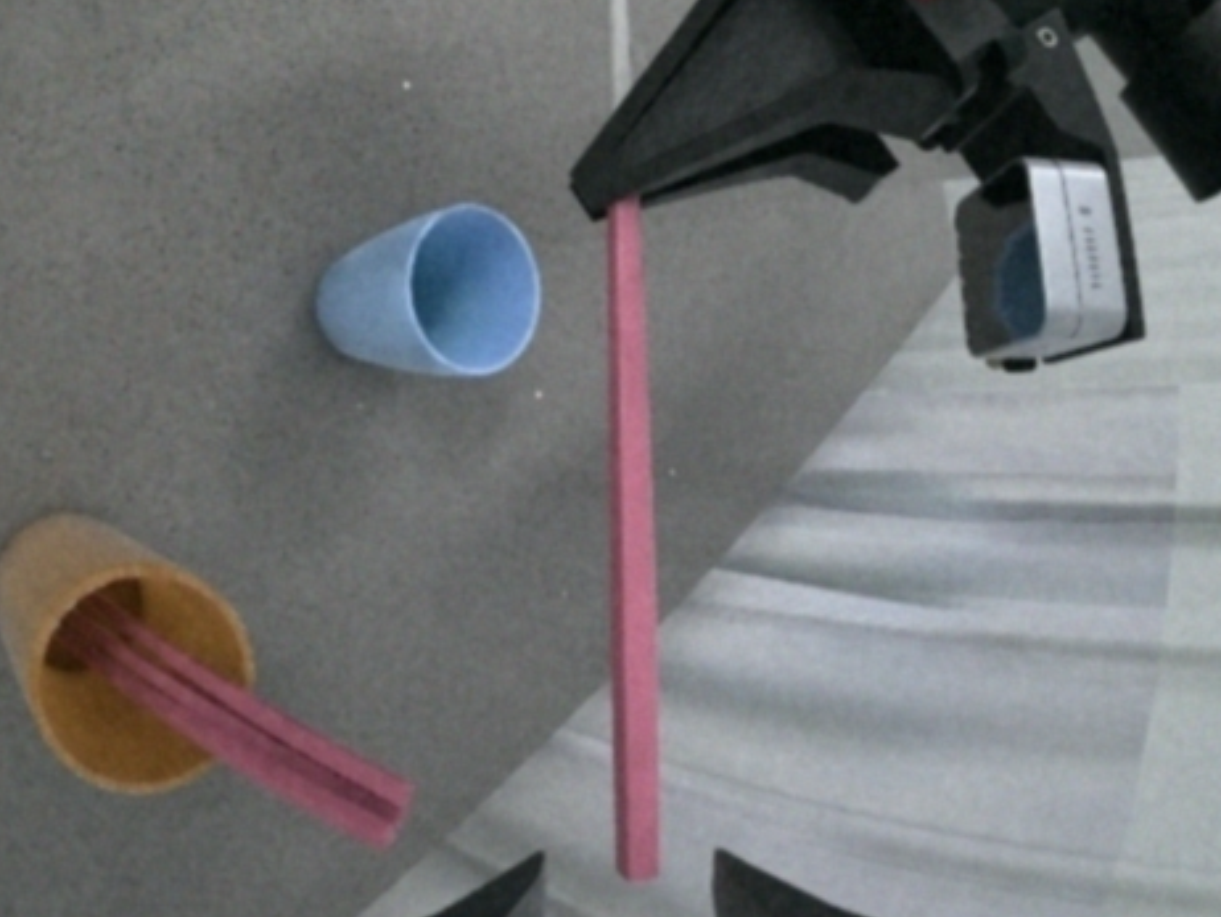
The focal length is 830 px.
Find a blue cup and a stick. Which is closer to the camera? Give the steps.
Blue cup: pixel (474, 270), depth ≈ 42.5 cm
Stick: pixel (632, 661), depth ≈ 16.1 cm
Depths: 16.1 < 42.5
Closer: stick
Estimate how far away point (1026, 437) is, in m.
0.76
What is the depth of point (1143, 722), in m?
0.42
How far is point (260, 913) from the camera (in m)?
0.36
